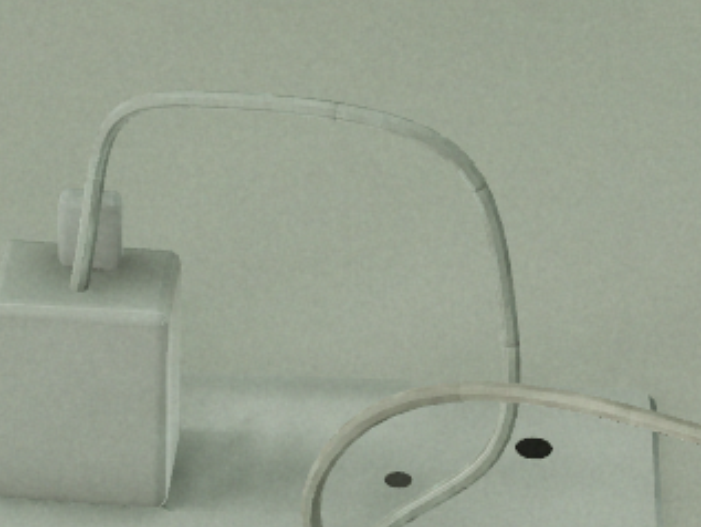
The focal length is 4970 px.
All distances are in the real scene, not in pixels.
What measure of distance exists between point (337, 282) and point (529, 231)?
0.053 meters

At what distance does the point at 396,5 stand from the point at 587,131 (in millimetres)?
78

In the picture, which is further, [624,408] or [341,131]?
[341,131]

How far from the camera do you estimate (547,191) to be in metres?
1.233

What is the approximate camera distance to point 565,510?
1117 mm

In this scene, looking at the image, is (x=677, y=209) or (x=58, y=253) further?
(x=677, y=209)

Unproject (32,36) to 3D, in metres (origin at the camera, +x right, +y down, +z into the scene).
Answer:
(-0.083, -0.059, 1.289)

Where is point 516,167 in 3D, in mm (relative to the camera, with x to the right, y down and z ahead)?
(41, -24, 1242)

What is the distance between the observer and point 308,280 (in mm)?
1196

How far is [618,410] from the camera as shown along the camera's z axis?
97.7 centimetres

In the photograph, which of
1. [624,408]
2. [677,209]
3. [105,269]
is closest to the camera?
[624,408]

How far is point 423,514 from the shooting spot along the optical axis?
1.114 meters

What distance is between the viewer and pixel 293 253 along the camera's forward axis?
120.5cm

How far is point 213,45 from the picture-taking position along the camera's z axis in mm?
1288

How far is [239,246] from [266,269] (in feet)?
0.038

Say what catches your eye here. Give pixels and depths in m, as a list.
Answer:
- white charger plug (67, 426): 1.102 m
- charging cable (93, 220): 1.084 m

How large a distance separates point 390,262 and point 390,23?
11.5 cm

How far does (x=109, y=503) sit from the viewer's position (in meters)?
1.112
